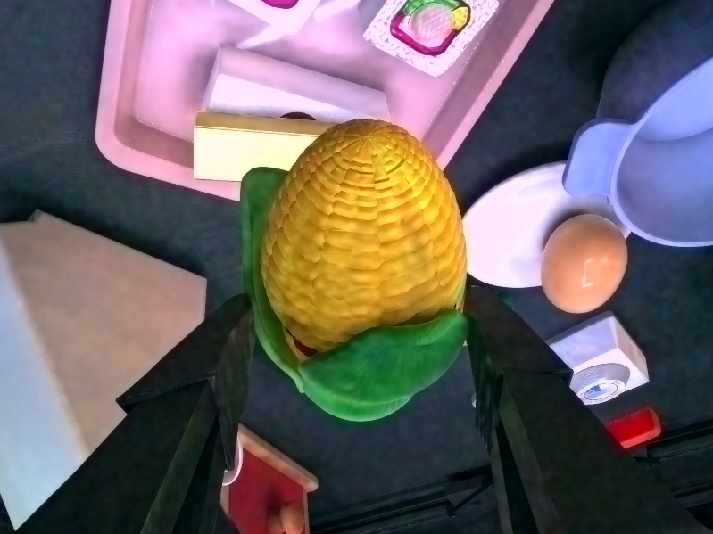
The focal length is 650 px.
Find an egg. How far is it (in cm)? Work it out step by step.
Location: (585, 278)
Edges: (560, 309), (605, 218)
Size in the image = √((605 - 560)² + (309 - 218)²) = 102 px
True size ≈ 5.5 cm
Distance from the camera = focal length · true size / size in the image = 650 · 5.5 / 102 = 35.0 cm
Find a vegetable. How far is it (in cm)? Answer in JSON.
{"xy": [355, 267], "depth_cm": 10.3}
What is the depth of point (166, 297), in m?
0.320
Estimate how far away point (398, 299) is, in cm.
10.8
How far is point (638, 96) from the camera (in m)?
0.240
